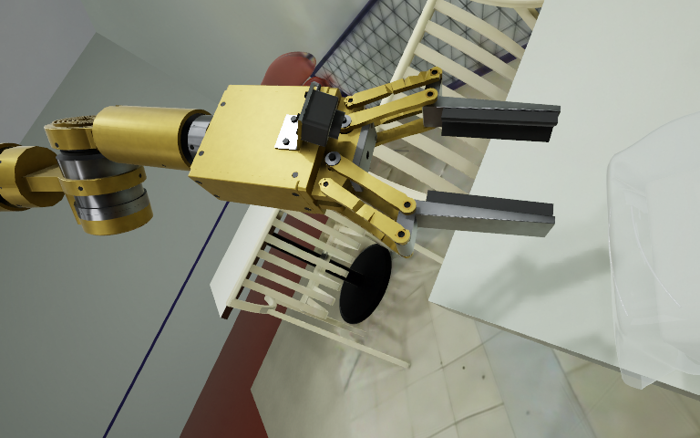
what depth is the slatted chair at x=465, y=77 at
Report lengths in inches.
29.0
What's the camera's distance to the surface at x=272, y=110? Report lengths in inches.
9.8
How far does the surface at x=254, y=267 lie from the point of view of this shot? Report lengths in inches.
46.3
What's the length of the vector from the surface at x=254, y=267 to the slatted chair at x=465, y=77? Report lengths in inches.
33.7
